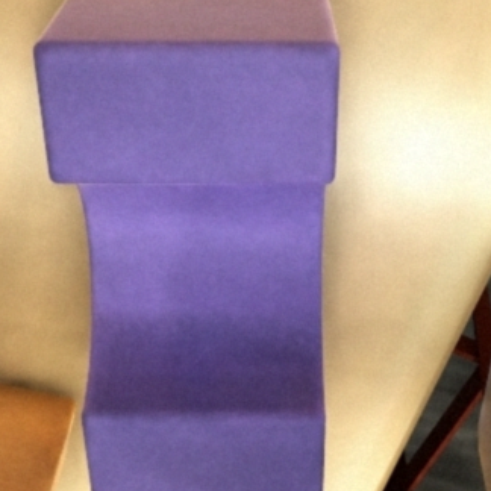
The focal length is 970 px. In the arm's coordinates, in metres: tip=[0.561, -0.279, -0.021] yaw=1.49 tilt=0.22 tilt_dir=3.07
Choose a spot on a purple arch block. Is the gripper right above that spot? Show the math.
Purple arch block: pixel (231, 65)
Where the gripper would land: (232, 217)
Error right in the image ≈ 0.001 m
Error up in the image ≈ 0.030 m
Image right, in the arm's axes = (cos(yaw), sin(yaw)) = (cos(1.49), sin(1.49)) = (0.081, 0.997)
Image up, in the arm's axes = (-sin(yaw), cos(yaw)) = (-0.997, 0.081)
Move = error right * image right + error up * image up = 0.001 * (0.081, 0.997) + 0.030 * (-0.997, 0.081) = (-0.030, 0.003) m
Goal = tip + move = (0.561, -0.279) + (-0.030, 0.003) = (0.531, -0.276) m
Distance to move = sqrt((-0.030)^2 + 0.003^2) = 0.030 m
Lined up (within 0.02 m)? 0.030 >= 0.02, so no
